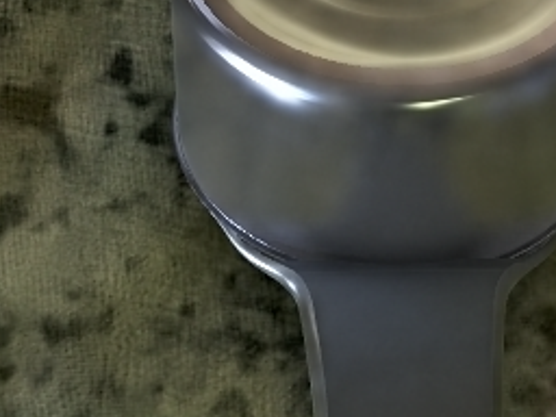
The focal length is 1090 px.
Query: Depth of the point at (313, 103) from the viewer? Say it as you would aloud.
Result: Fourteen centimetres
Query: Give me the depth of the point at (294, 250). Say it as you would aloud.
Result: Sixteen centimetres
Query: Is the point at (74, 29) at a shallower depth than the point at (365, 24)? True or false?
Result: False
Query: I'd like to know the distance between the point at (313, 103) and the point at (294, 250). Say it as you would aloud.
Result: Three centimetres
